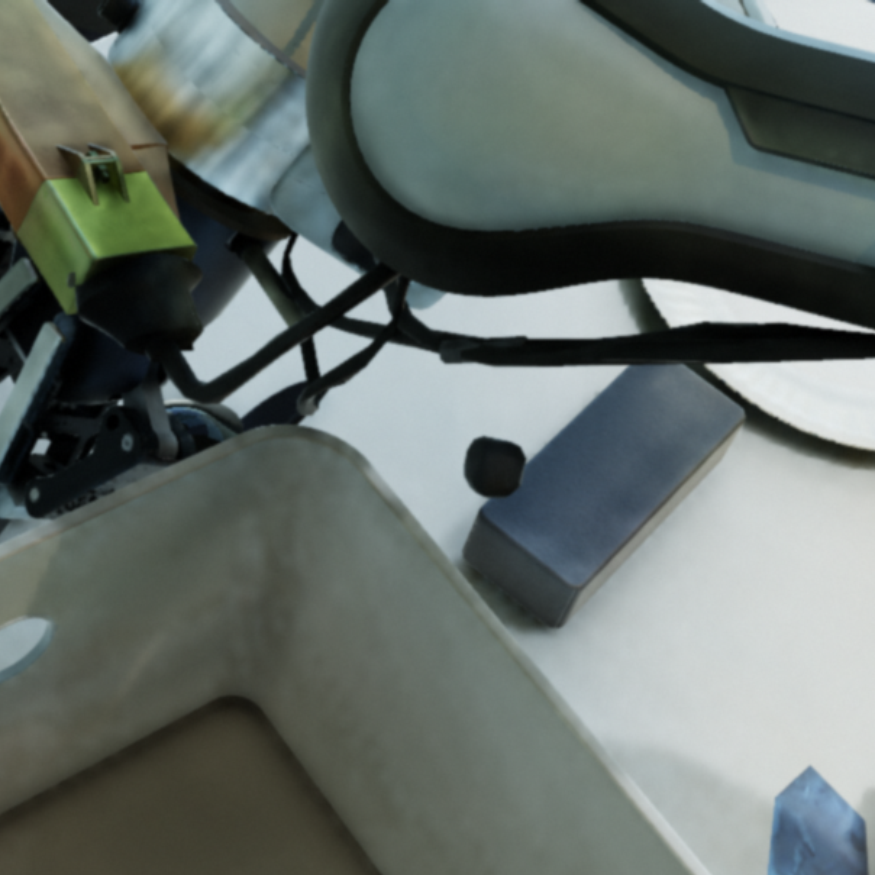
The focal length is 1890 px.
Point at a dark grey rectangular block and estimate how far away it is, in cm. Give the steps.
Location: (549, 572)
Endpoints: (554, 437), (653, 531)
Size in pixels = sqrt((653 - 554)^2 + (531 - 437)^2) = 137 px
True size: about 5.5 cm
Depth = focal length * true size / size in pixels = 1890 * 5.5 / 137 = 75.9 cm
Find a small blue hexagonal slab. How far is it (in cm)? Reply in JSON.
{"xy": [807, 843], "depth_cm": 70.5}
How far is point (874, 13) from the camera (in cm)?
99.0
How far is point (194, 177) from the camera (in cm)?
59.1
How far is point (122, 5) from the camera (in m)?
0.592
